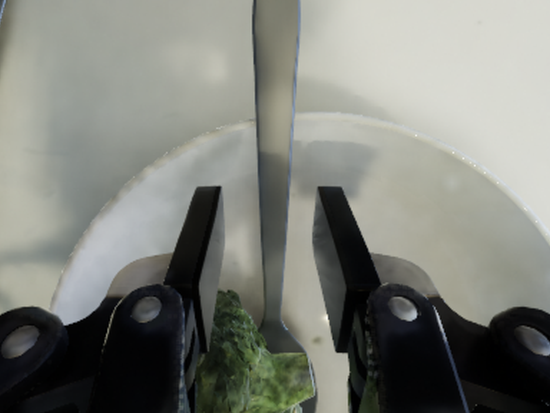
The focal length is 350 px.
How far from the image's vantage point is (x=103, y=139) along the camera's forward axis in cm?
16.1

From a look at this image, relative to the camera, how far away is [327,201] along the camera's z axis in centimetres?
9.2

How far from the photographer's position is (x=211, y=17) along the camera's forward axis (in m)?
0.15

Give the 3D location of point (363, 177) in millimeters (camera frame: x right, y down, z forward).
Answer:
(35, -14, 144)

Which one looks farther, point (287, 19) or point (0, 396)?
point (287, 19)

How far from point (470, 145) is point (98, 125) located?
177mm

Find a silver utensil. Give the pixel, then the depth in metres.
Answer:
(272, 134), 0.106 metres

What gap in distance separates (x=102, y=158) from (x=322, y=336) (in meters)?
0.13

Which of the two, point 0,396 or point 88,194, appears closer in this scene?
point 0,396

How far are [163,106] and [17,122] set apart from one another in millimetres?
71

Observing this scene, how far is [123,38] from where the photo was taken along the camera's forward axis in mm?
155

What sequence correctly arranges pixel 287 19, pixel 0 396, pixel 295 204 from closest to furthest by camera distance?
1. pixel 0 396
2. pixel 287 19
3. pixel 295 204

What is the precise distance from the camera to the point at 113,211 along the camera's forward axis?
0.11 metres

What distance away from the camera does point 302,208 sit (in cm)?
15.6

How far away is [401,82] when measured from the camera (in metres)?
0.16

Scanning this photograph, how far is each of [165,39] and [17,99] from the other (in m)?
0.08

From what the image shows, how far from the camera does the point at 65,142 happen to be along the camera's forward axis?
16.1 cm

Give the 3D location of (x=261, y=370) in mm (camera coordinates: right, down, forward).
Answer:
(-5, 51, 120)
